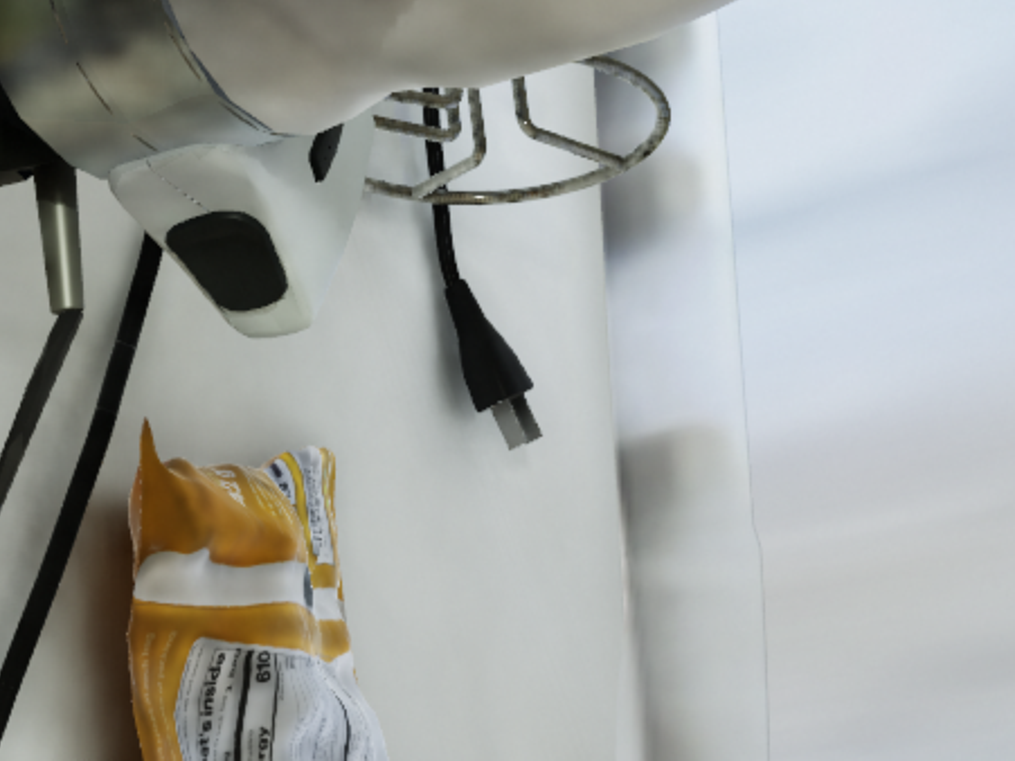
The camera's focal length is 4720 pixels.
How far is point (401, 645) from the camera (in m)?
1.58
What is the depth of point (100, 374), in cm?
146.9
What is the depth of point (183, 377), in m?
1.51
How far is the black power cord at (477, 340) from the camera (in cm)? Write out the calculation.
Physical span: about 7.4 cm
Opposite edges: (436, 253), (526, 443)
Apparent span = sqrt((526 - 436)^2 + (443 - 253)^2) = 210 px
Depth = focal length * physical span / apparent span = 4720 * 7.4 / 210 = 166.3 cm
